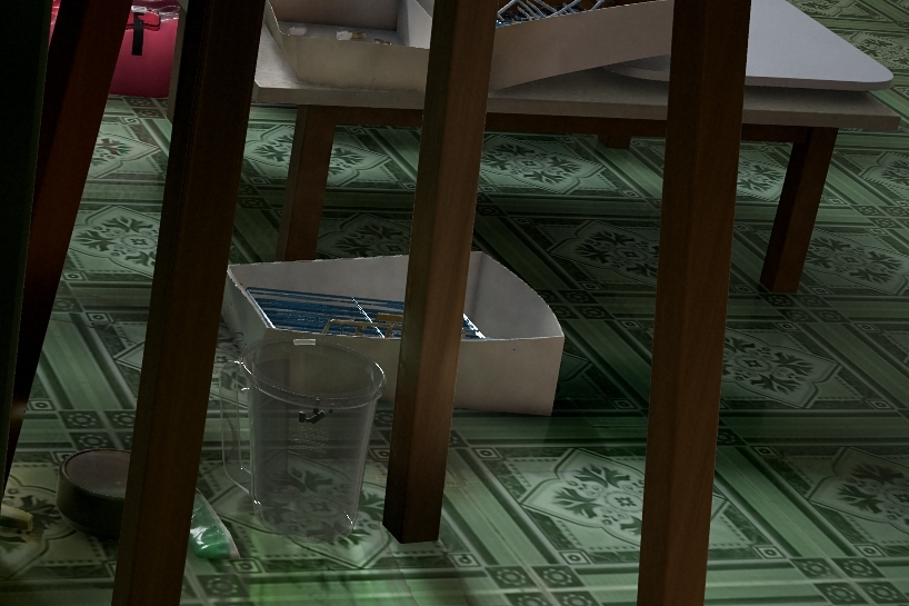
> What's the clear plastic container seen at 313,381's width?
0.14m or so.
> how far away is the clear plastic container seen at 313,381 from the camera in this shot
It's about 2.19m away.
